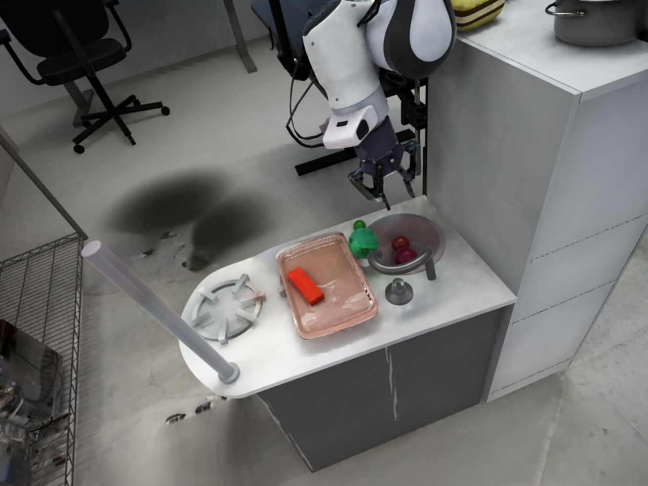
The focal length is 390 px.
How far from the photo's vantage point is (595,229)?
610 millimetres

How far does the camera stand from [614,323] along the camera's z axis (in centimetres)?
110.7

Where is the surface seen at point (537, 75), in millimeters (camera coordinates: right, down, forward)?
(249, -195, 458)

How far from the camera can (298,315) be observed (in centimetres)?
69.3

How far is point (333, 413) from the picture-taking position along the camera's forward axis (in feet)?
2.602

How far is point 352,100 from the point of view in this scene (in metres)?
0.607

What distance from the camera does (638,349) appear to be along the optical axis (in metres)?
1.047

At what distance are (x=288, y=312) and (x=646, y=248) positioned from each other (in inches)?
48.20

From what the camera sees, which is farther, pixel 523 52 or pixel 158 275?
pixel 158 275

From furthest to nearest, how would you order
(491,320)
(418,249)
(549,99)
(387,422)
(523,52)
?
(387,422) > (418,249) > (491,320) > (523,52) > (549,99)

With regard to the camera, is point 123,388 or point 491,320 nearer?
point 491,320

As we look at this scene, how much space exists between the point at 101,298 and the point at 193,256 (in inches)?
14.98

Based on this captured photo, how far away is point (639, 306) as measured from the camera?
44.45 inches

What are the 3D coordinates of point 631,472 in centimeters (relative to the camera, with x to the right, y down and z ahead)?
(67.7, 50.6, 86.7)

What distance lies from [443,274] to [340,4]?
47.3 centimetres

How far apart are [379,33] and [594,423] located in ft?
3.299

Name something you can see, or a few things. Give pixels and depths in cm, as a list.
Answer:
- orange red block [316,297]: 70.0 cm
- green ball [362,243]: 72.1 cm
- pink tray [333,269]: 75.9 cm

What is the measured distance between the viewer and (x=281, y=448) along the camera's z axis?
103.5 centimetres
